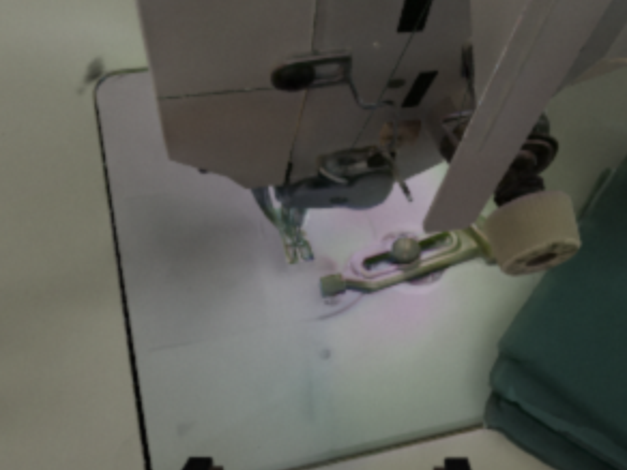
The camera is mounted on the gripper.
The picture puts the small beige cylinder at pixel (522, 250) at a depth of 15.1 centimetres.
Edge to edge, the small beige cylinder at pixel (522, 250) spans 1.9 centimetres.
